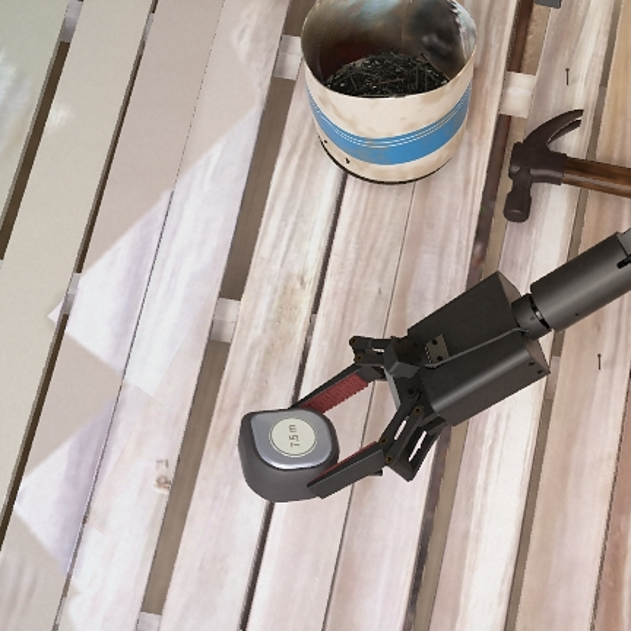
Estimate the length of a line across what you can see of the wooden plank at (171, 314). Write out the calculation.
True span ≈ 7.2 cm
Opposite edges: (143, 307), (213, 325)
Span in pixels = √((213 - 143)² + (325 - 307)²) = 72 px
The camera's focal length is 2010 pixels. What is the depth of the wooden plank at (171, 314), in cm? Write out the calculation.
Distance from the camera = focal length · true span / span in pixels = 2010 · 7.2 / 72 = 201.0 cm
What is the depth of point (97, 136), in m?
2.070
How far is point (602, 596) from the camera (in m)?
1.855
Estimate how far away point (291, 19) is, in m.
2.285
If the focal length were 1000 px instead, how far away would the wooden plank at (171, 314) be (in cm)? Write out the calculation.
Distance from the camera = focal length · true span / span in pixels = 1000 · 7.2 / 72 = 100.0 cm
